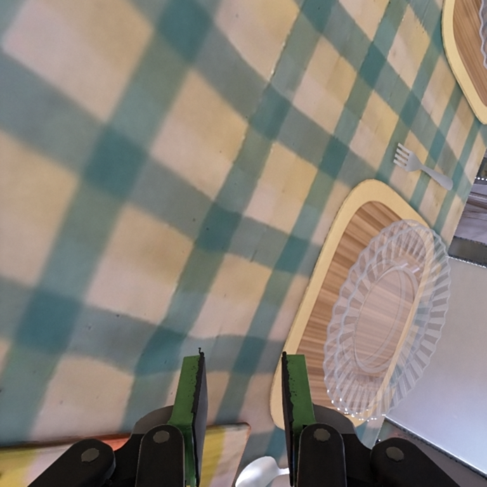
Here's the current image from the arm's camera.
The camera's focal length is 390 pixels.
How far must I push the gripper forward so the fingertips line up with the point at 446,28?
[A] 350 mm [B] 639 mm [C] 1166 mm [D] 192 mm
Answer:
A
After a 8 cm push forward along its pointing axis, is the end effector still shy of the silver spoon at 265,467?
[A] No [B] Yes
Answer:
B
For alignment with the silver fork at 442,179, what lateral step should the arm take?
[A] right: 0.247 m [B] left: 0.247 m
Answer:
A
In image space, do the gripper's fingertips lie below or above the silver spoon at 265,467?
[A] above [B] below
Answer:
A
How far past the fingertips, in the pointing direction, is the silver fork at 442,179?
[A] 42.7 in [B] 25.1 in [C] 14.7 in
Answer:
C
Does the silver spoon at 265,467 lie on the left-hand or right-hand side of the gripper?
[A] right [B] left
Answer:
A
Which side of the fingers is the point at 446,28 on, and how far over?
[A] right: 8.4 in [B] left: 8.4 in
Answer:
A
